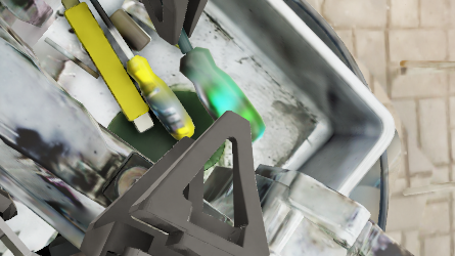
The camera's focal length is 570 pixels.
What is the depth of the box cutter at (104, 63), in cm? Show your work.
Real size ≈ 2.6 cm
Edges: (96, 69), (117, 56)
Apparent size = √((117 - 96)² + (69 - 56)²) = 25 px
Distance = focal length · real size / apparent size = 570 · 2.6 / 25 = 59.3 cm
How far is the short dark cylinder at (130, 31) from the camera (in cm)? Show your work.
Real size ≈ 4.7 cm
Edges: (112, 13), (145, 46)
Apparent size = √((145 - 112)² + (46 - 13)²) = 47 px
Distance = focal length · real size / apparent size = 570 · 4.7 / 47 = 57.0 cm
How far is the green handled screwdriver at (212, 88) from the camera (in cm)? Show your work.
Real size ≈ 2.3 cm
Edges: (199, 99), (230, 75)
Apparent size = √((230 - 199)² + (99 - 75)²) = 39 px
Distance = focal length · real size / apparent size = 570 · 2.3 / 39 = 33.6 cm
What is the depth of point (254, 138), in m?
0.330
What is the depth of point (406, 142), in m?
1.672
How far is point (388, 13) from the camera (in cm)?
164.8
